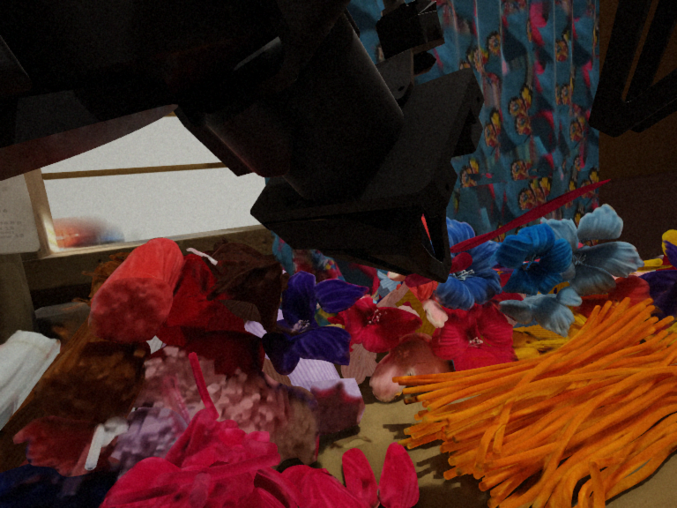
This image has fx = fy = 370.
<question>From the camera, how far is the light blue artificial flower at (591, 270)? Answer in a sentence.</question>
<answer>Its depth is about 49.1 centimeters.</answer>
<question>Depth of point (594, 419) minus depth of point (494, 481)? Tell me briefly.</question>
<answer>By about 6.9 centimeters.</answer>
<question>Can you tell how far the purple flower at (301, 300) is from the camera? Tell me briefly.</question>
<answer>Looks like 36.1 centimeters.</answer>
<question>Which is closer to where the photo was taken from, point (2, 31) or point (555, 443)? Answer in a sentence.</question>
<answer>That's point (2, 31).</answer>
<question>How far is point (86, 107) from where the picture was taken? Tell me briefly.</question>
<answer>Roughly 7.1 centimeters from the viewpoint.</answer>
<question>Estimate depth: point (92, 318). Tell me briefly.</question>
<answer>26.2 centimeters or so.</answer>
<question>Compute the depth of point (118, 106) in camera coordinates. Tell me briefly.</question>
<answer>About 7.7 centimeters from the camera.</answer>
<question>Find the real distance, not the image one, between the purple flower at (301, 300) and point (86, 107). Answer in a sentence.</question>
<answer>That's roughly 29.9 centimeters.</answer>
